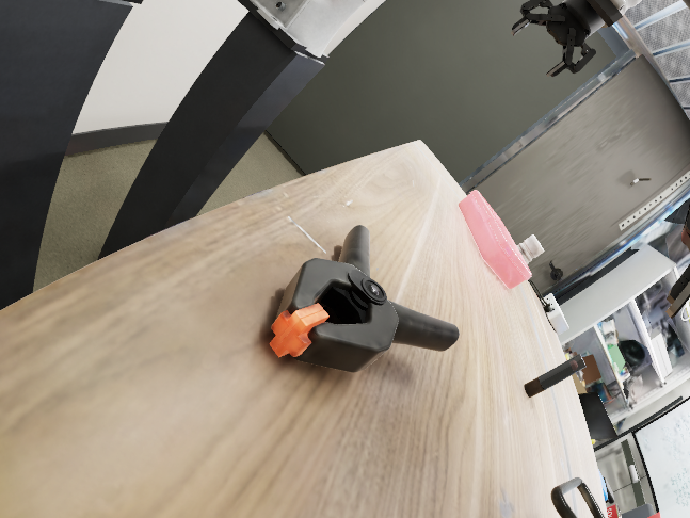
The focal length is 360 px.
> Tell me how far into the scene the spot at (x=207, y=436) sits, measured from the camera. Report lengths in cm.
9.3 centimeters
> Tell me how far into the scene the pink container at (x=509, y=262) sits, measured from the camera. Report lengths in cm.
59.9 centimeters
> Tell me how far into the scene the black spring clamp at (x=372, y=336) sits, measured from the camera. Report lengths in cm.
14.4 centimeters
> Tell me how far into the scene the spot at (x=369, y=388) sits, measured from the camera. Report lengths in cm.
16.5 centimeters
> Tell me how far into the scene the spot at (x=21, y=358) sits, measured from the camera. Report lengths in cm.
6.3 centimeters
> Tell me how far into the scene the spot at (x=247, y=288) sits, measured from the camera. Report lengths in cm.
14.5 centimeters
